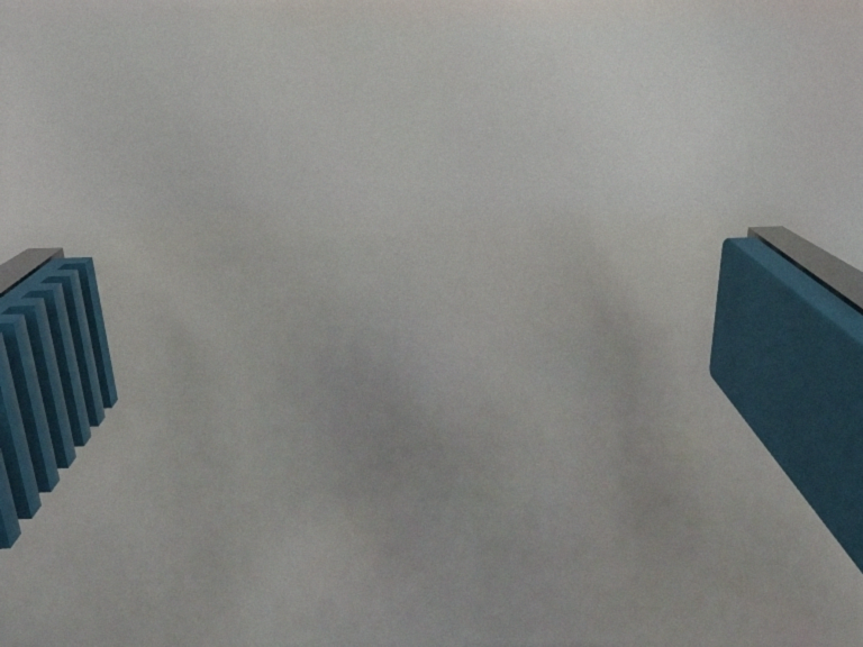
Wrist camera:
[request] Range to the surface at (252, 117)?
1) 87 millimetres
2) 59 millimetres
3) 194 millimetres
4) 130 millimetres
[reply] 4
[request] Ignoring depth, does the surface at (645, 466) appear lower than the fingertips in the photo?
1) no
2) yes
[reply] 2
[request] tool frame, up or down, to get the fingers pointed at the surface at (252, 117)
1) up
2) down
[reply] 1
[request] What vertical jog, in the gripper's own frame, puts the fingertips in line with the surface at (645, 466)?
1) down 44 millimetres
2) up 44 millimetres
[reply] 1
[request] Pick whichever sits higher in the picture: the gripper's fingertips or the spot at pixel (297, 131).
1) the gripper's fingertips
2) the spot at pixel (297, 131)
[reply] 2
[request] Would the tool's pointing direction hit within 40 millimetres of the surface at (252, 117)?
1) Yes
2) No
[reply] 1
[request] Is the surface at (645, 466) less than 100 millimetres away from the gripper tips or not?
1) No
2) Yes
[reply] 2
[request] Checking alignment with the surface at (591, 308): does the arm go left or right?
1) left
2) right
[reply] 2
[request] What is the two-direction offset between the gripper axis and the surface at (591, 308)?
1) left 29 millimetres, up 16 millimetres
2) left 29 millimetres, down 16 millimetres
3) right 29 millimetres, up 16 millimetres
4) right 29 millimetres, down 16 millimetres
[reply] 4
